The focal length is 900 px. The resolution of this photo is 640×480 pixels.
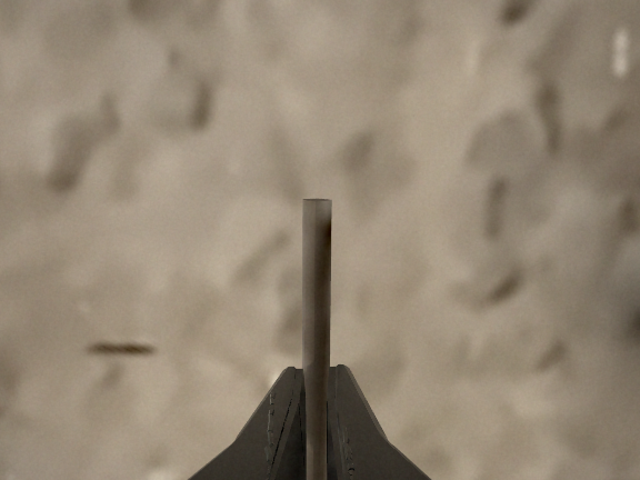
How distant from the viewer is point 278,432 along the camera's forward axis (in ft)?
0.37

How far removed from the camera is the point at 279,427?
0.373 ft

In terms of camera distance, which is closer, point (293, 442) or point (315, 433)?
point (293, 442)

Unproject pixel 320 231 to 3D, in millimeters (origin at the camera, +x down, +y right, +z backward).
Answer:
(-1, 0, -144)

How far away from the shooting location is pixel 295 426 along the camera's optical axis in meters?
0.12

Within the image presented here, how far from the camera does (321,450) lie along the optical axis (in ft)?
0.50

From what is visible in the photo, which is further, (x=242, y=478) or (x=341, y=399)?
(x=341, y=399)

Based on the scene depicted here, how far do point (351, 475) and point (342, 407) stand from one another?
25 millimetres

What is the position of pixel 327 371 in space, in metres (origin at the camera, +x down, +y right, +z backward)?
(0.022, 0.001, -0.150)

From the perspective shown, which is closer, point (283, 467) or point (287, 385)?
point (283, 467)

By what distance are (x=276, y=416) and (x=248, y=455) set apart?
1.5 centimetres

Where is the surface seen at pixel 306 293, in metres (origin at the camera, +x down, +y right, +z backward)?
(0.009, -0.002, -0.147)

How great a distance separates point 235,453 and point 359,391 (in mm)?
29

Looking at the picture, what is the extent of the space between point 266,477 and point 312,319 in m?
0.05

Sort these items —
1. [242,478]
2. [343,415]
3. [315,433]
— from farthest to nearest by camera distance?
[315,433] > [343,415] > [242,478]

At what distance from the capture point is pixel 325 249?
0.476ft

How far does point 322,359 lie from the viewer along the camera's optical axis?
0.15m

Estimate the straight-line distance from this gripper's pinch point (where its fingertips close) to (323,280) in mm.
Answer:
13

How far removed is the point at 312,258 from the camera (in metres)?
0.14

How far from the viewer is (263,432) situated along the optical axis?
0.11m

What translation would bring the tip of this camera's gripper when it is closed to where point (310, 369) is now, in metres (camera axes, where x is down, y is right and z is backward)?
(0.003, -0.001, -0.006)

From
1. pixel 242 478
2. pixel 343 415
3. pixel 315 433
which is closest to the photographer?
pixel 242 478

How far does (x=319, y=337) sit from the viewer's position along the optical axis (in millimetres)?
148
